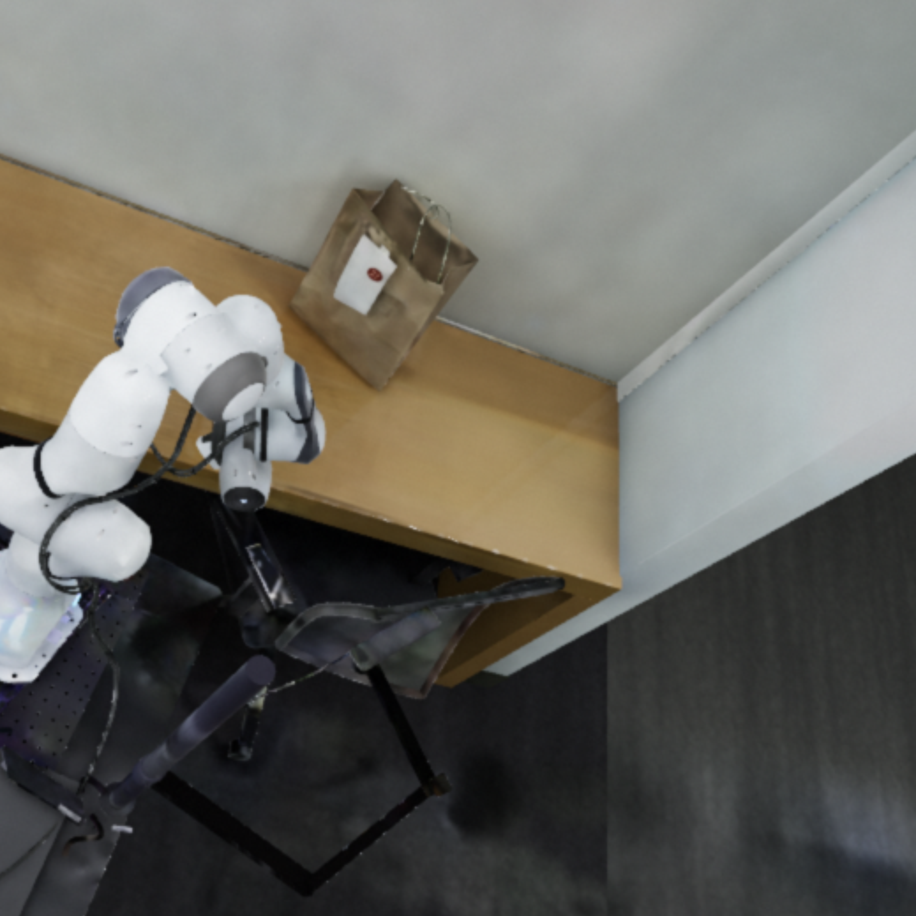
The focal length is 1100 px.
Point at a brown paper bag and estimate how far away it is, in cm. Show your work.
Position in the image: (406, 274)
Edges: (326, 235), (435, 317)
Apparent size = sqrt((435 - 326)^2 + (317 - 235)^2) = 136 px
Physical size: about 26.4 cm
Distance from the camera = focal length * physical size / apparent size = 1100 * 26.4 / 136 = 213.5 cm
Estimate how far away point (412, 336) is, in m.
2.123
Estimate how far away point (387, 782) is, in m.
2.859
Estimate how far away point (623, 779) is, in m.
3.190
